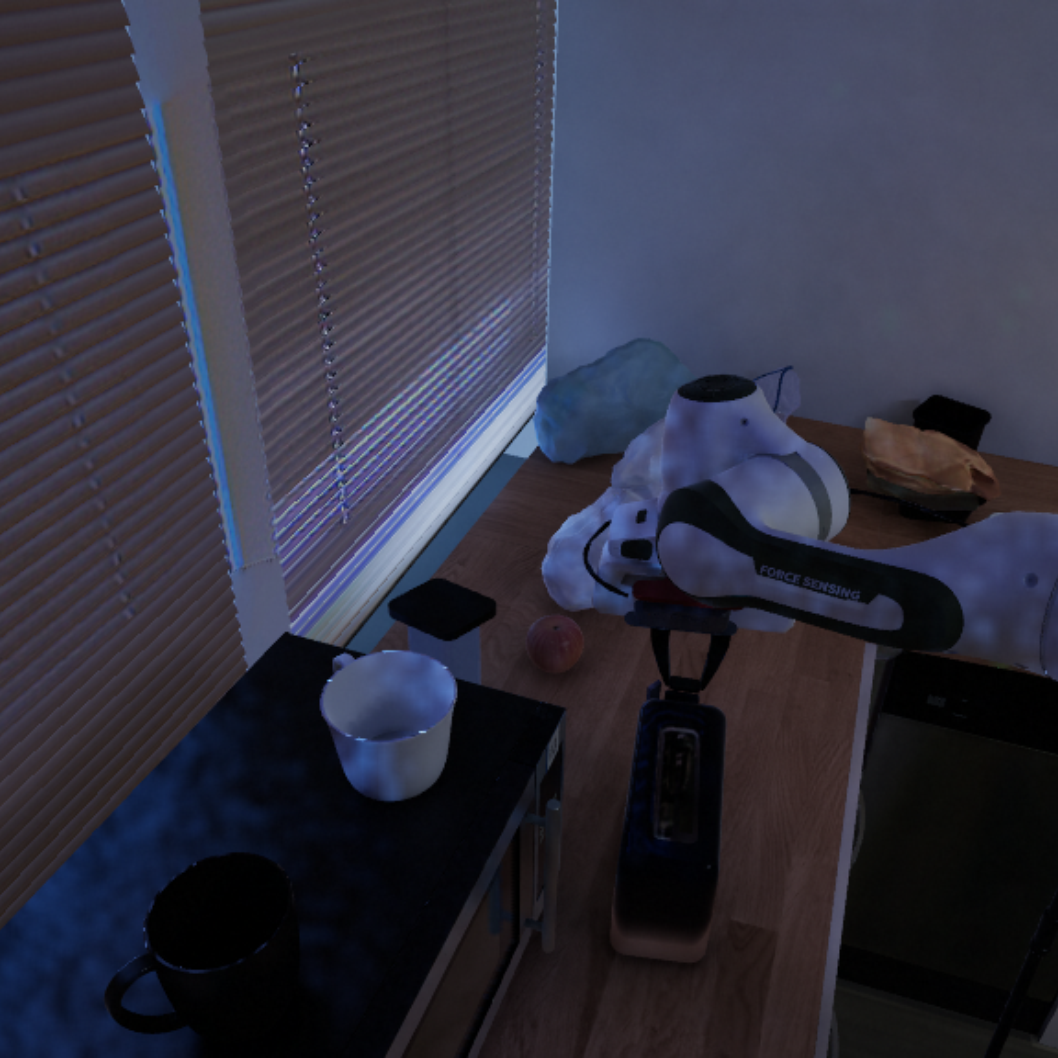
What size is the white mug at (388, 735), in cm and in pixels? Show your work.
Physical size ≈ 12.2 cm
Opposite edges: (388, 650), (388, 800)
Apparent size = 800 - 650 = 150 px
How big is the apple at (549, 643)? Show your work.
Physical size ≈ 7.6 cm
Opposite edges: (525, 643), (583, 643)
Apparent size = 583 - 525 = 58 px
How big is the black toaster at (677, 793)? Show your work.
Physical size ≈ 27.5 cm
Opposite edges: (655, 958), (694, 679)
Apparent size = √((694 - 655)² + (958 - 679)²) = 282 px
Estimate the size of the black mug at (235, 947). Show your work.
Physical size ≈ 9.2 cm
Opposite edges: (143, 936), (299, 955)
Apparent size = √((299 - 143)² + (955 - 936)²) = 157 px
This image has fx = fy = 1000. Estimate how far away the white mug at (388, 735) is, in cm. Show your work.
Distance from the camera = focal length · physical size / apparent size = 1000 · 12.2 / 150 = 81.3 cm
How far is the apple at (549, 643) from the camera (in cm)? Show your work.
Distance from the camera = focal length · physical size / apparent size = 1000 · 7.6 / 58 = 131.0 cm
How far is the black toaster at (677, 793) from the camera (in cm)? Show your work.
Distance from the camera = focal length · physical size / apparent size = 1000 · 27.5 / 282 = 97.5 cm
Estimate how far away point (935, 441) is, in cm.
174.4
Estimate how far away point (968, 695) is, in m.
1.539
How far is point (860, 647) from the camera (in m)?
1.423
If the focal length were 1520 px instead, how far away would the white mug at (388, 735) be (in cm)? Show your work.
Distance from the camera = focal length · physical size / apparent size = 1520 · 12.2 / 150 = 123.6 cm
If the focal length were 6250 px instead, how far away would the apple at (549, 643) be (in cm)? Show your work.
Distance from the camera = focal length · physical size / apparent size = 6250 · 7.6 / 58 = 819.0 cm
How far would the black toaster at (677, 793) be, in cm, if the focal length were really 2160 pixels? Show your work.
Distance from the camera = focal length · physical size / apparent size = 2160 · 27.5 / 282 = 210.6 cm
